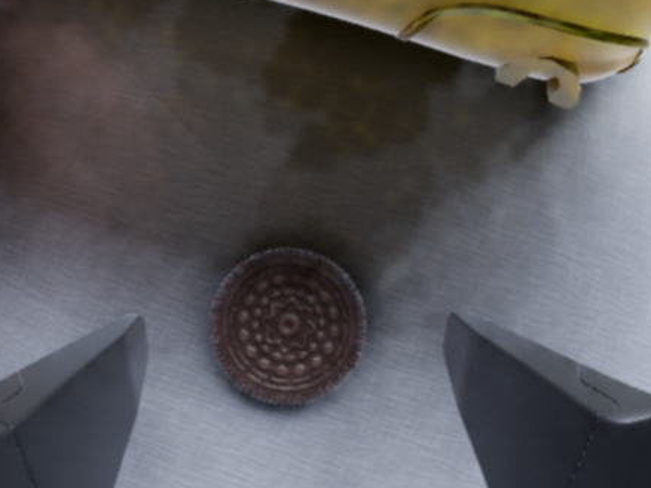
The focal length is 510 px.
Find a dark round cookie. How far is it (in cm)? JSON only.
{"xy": [296, 342], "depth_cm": 13.7}
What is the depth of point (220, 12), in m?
0.16
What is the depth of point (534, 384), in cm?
7.1
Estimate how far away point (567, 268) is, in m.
0.15
